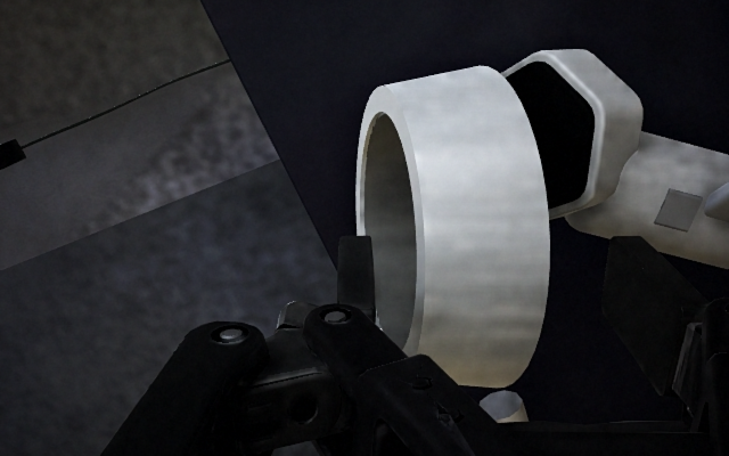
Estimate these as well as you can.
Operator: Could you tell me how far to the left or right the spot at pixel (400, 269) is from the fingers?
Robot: 1.6 cm left.
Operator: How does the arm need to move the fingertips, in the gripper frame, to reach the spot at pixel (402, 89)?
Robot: 1.9 cm left, then 4.0 cm up, then 2.1 cm forward.
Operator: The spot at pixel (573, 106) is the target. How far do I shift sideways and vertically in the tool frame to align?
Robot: 2.8 cm right, then 3.4 cm up.
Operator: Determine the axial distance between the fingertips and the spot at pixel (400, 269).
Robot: Approx. 5.1 cm.
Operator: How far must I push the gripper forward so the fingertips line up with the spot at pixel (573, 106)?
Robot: Approx. 2.7 cm.
